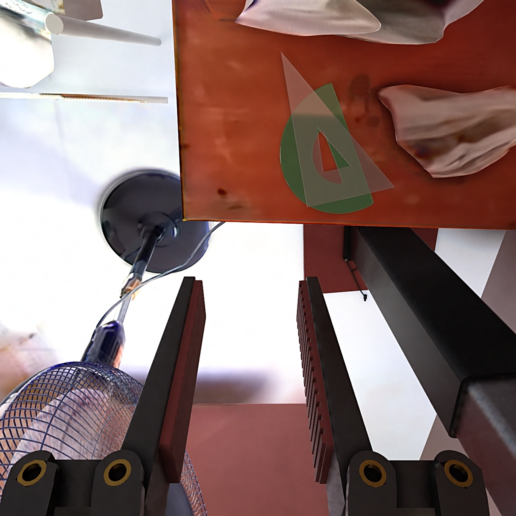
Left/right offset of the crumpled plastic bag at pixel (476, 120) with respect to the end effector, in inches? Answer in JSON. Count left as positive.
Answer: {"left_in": -5.6}
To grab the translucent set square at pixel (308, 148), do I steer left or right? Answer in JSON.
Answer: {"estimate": "right"}
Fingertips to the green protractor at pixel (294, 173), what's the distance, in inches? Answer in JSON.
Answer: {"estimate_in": 6.6}
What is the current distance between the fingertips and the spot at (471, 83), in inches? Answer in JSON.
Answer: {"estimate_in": 9.6}
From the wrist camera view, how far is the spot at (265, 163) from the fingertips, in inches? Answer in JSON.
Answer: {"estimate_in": 6.6}
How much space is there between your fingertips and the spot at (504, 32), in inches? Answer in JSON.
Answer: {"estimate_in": 10.5}
